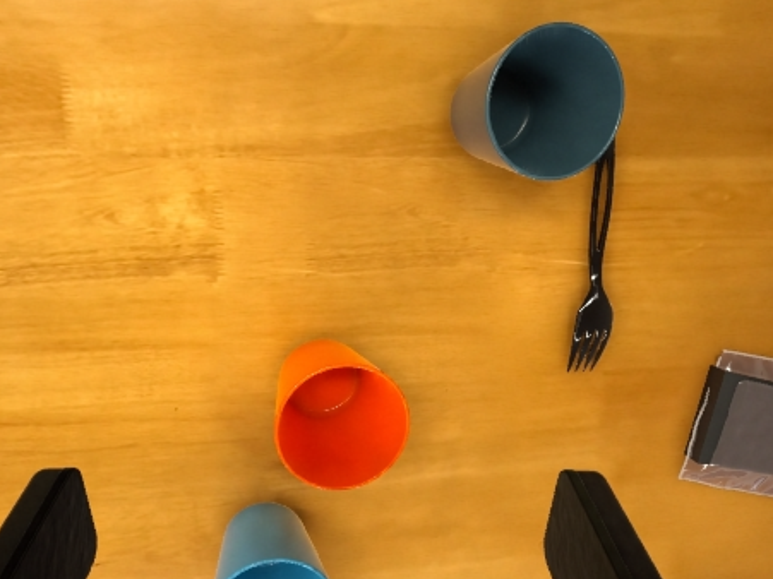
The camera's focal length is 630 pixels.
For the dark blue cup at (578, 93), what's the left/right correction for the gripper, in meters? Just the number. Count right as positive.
+0.140

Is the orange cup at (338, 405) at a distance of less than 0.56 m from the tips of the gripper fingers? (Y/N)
Y

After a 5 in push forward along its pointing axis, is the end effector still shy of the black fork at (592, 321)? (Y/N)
Y

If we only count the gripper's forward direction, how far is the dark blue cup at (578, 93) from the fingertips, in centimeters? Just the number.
27.5

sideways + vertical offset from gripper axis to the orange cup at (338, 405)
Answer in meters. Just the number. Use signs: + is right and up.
+0.005, -0.163

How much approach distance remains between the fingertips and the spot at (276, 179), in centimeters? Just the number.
28.5

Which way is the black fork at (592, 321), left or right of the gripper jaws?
right

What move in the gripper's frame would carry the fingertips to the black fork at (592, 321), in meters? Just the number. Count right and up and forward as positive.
+0.180, -0.112, +0.287

